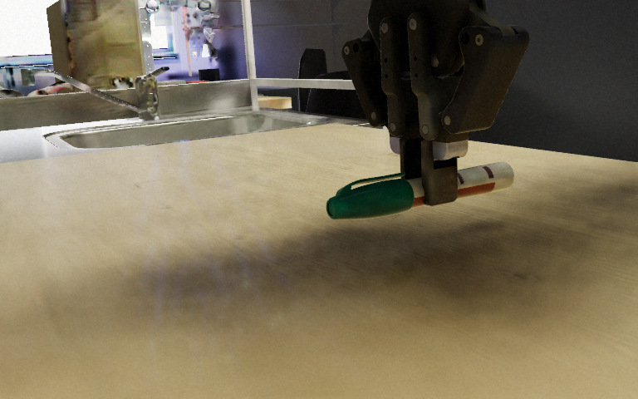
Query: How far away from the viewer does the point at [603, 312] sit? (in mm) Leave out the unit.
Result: 285
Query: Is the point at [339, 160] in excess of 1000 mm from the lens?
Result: No
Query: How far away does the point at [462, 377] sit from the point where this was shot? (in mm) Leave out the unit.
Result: 238
